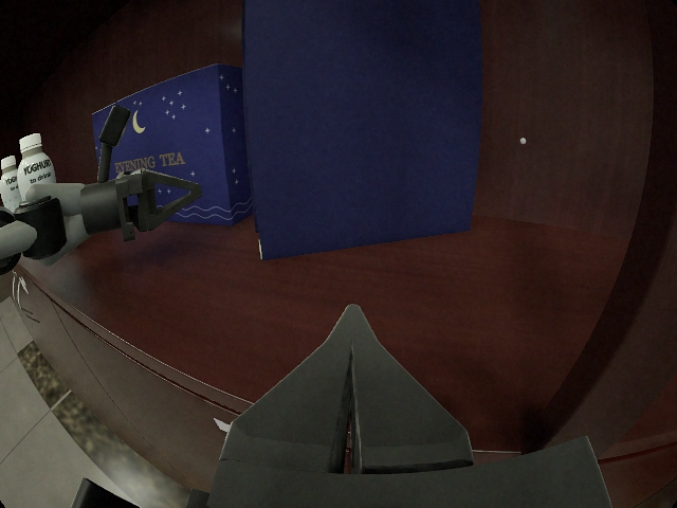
Operator: Find the distance between the point at column 330, row 316 and the camera.
Options: 61.4 cm | 21.2 cm | 36.1 cm
Robot: 21.2 cm
Operator: Which is the closer of the two, the point at column 373, row 159 or the point at column 208, row 135?
Options: the point at column 208, row 135 | the point at column 373, row 159
Robot: the point at column 373, row 159
Operator: For this image, determine the depth of the point at column 619, row 252.
Options: 29.5 cm | 141.2 cm | 64.5 cm | 308.7 cm
Robot: 29.5 cm
